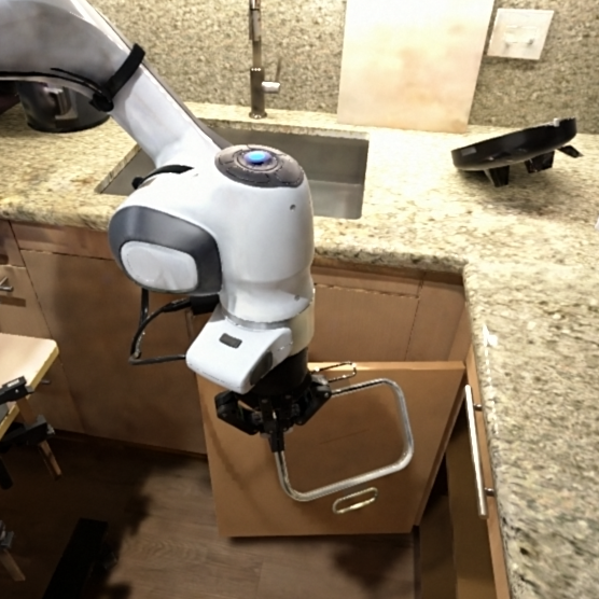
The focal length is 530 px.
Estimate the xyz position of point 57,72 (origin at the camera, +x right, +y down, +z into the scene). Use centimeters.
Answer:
(-20.4, -19.1, 43.6)

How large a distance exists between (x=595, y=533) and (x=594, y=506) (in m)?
0.031

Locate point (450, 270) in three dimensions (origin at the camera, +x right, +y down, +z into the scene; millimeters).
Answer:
(258, -49, 912)

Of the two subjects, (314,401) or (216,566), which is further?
(216,566)

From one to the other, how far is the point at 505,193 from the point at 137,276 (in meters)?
0.866

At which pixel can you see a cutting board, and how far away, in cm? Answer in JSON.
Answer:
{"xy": [420, 50], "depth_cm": 121.6}

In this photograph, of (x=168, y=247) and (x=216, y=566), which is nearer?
(x=168, y=247)

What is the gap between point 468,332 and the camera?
934 millimetres

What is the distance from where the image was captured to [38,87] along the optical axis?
3.836 feet

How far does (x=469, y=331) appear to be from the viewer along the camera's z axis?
3.041 feet

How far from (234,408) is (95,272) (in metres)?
0.646

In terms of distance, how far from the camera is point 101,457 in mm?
1548

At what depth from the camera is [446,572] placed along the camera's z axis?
1.230 metres

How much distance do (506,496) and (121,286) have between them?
815 millimetres

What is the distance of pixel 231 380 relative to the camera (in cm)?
44.1

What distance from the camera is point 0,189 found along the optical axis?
1.028 meters

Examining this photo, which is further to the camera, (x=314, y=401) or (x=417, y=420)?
(x=417, y=420)

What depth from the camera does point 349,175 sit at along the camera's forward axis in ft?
4.531
